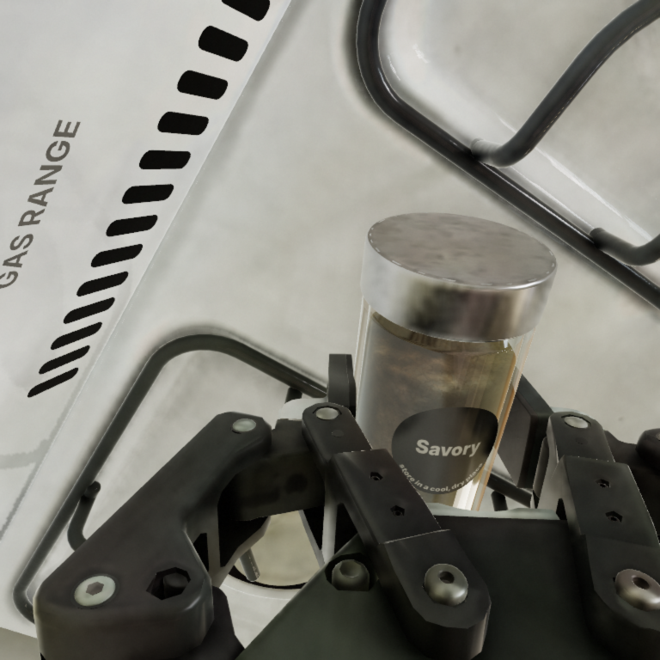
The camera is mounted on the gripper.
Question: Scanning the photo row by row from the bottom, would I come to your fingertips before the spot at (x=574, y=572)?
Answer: No.

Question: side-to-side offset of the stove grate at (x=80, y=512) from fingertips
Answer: 142 mm left.

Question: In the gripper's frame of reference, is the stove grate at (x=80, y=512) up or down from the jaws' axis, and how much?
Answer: 90 mm down.

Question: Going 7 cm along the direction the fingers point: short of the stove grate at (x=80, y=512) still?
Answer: No.

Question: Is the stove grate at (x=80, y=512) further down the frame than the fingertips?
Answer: Yes.

